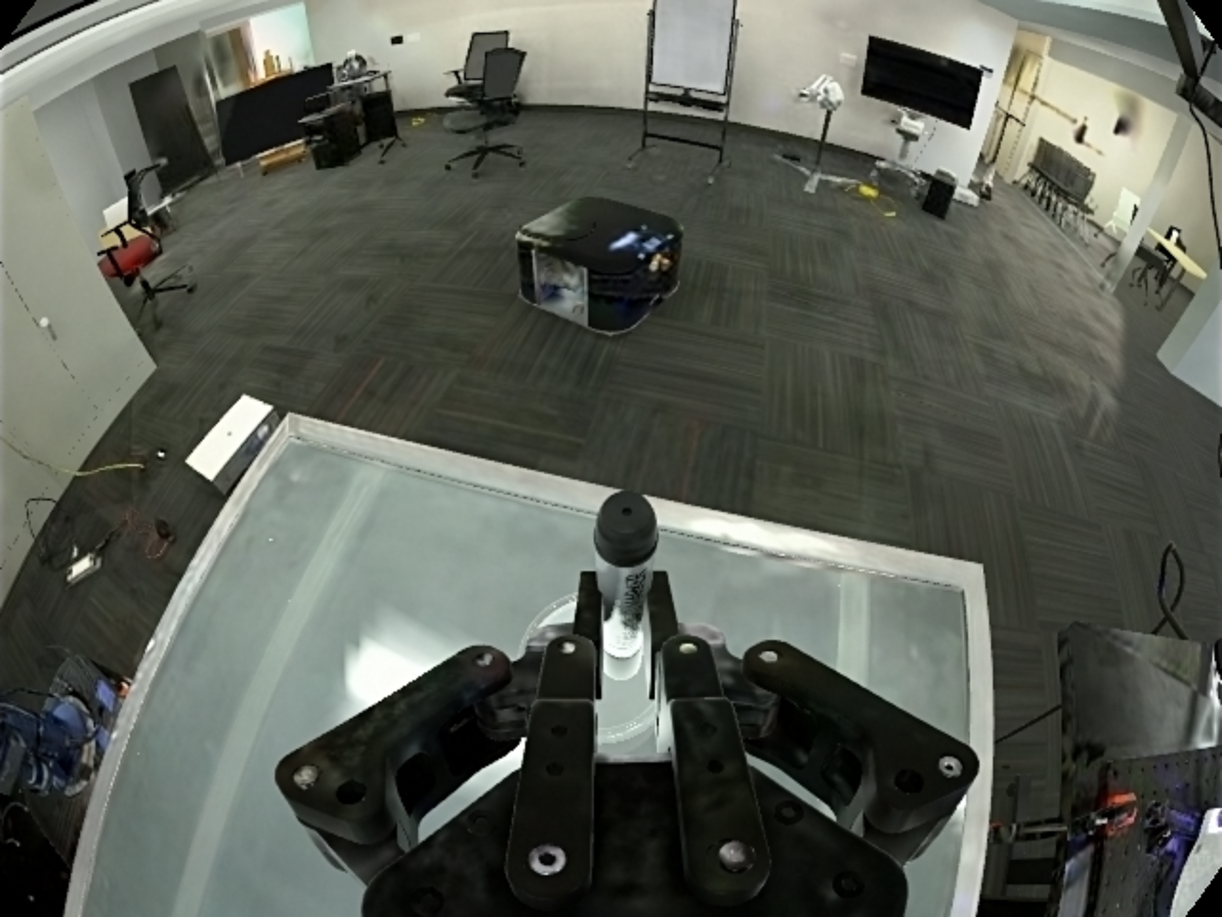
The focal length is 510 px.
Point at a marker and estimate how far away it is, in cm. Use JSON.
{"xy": [613, 532], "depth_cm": 10.9}
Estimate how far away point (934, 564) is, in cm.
34.6
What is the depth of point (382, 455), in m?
0.403
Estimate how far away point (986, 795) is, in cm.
22.9
